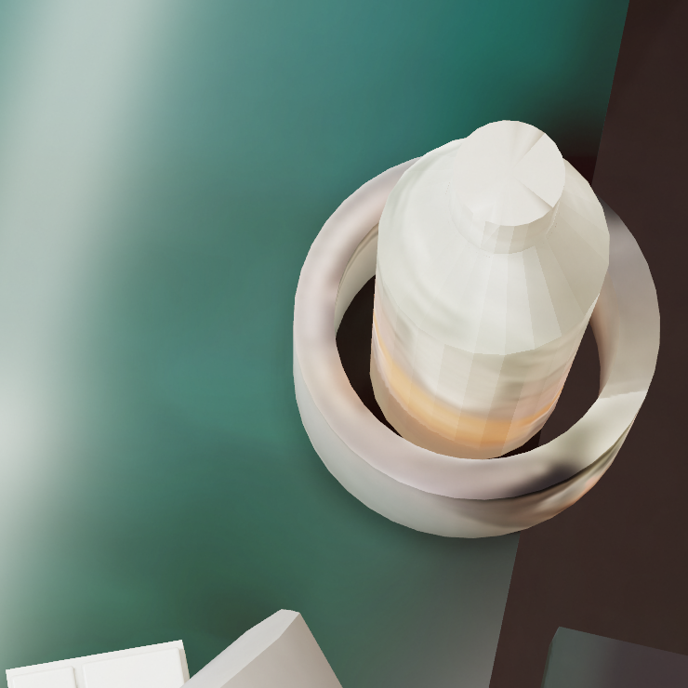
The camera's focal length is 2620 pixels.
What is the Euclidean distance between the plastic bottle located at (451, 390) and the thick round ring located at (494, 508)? 46 millimetres
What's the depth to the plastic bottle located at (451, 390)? 679 millimetres
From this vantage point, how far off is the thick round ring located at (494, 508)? 709 millimetres
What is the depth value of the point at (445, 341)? 642 millimetres
